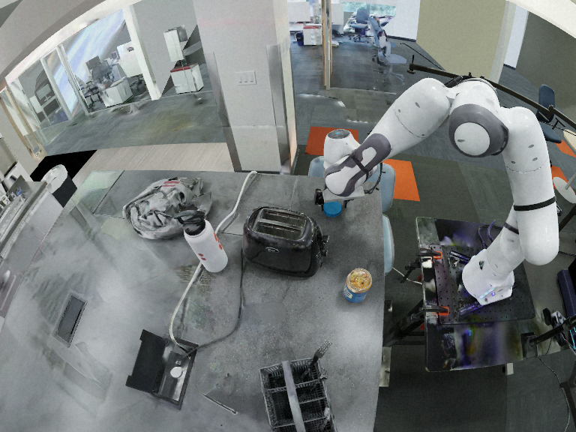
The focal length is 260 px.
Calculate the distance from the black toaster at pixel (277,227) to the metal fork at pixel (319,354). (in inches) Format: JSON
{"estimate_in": 15.2}
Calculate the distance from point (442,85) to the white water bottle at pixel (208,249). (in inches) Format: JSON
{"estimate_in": 29.7}
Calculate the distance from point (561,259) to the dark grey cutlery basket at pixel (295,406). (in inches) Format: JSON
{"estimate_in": 52.0}
